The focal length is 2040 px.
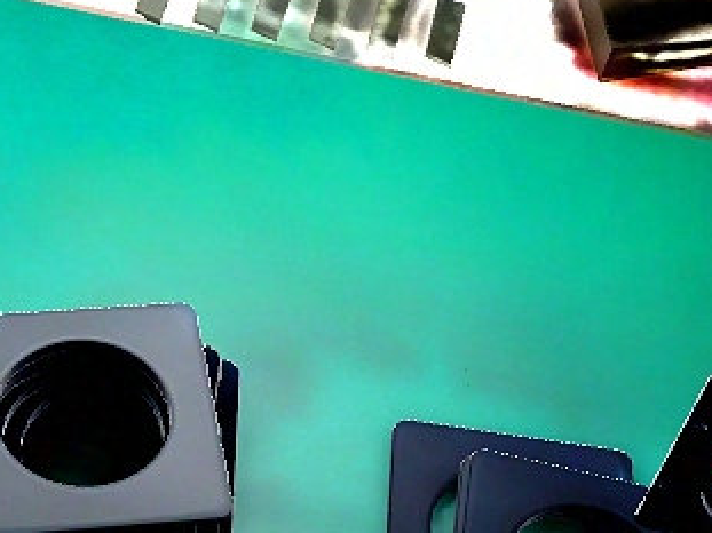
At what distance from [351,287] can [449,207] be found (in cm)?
19.0

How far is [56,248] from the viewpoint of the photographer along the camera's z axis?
95.59 inches

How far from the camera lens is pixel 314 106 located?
2642 millimetres

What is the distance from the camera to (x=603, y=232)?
2.58 m

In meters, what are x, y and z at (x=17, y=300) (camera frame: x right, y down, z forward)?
(-0.397, 0.040, 2.369)

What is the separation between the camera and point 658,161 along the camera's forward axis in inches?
105.35

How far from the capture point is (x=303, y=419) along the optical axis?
2.33m

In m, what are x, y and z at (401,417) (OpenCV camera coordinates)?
(0.052, 0.174, 2.353)

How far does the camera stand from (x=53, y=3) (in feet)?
8.80

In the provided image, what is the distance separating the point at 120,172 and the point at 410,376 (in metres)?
0.45

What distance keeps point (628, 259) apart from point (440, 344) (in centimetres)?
28.9

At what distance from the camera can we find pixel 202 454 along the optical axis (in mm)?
2077

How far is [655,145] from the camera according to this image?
2.69m

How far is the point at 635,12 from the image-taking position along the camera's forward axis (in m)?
2.73

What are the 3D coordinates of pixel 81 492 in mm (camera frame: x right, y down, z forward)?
(-274, 227, 2021)
